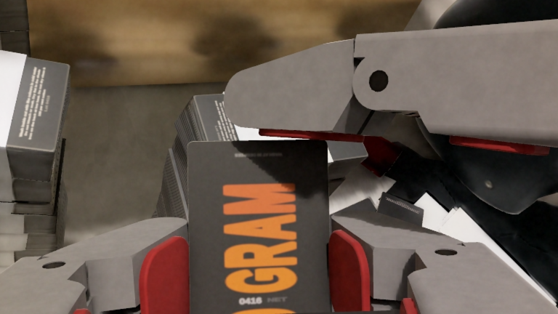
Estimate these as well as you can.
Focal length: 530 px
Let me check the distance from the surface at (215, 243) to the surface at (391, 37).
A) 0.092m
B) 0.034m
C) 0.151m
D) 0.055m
A
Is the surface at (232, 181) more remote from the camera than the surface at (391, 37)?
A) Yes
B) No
A
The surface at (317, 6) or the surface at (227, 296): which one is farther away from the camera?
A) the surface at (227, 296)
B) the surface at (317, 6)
B
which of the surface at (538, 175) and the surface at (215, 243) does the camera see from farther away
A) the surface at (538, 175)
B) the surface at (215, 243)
A
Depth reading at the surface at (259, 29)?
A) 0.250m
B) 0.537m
B
